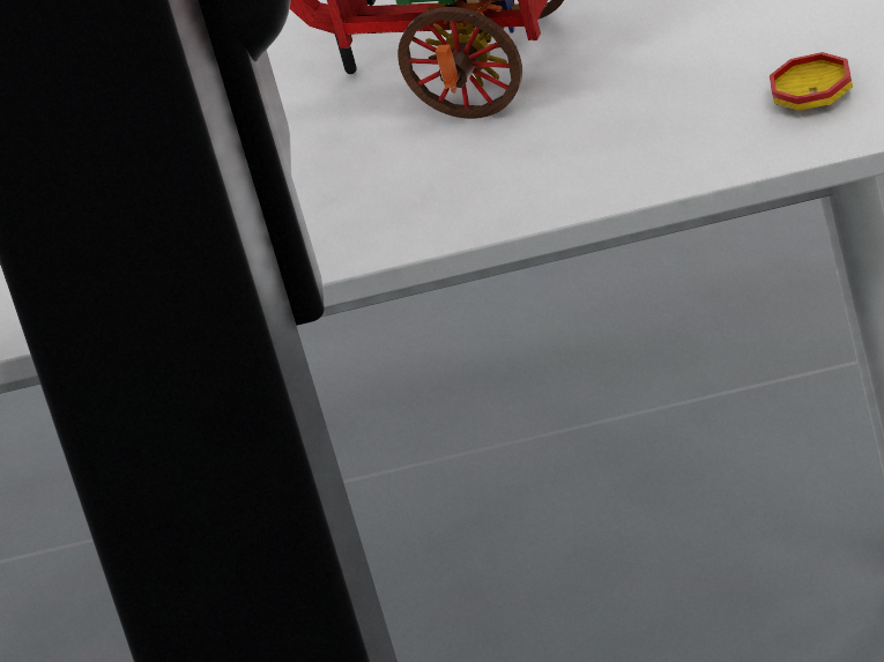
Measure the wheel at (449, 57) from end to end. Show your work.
Real size ≈ 10.0 cm
Edge pixels: (403, 34), (517, 91)
Apparent size = sqrt((517 - 403)^2 + (91 - 34)^2) = 127 px
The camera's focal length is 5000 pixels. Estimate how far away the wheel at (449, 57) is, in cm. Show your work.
Distance = focal length * real size / apparent size = 5000 * 10.0 / 127 = 393.7 cm
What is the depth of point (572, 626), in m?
4.681
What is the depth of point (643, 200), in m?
3.785
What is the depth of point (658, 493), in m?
4.838
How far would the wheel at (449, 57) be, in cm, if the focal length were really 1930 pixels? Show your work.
Distance = focal length * real size / apparent size = 1930 * 10.0 / 127 = 152.0 cm
